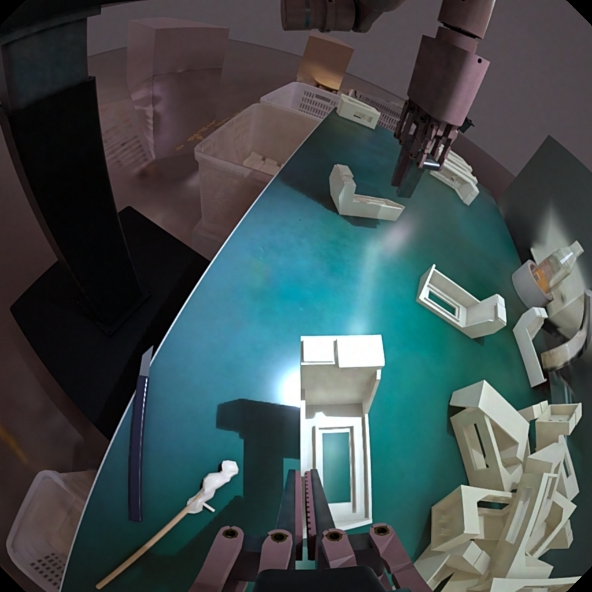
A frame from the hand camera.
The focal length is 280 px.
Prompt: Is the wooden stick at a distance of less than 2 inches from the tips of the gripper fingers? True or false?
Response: False

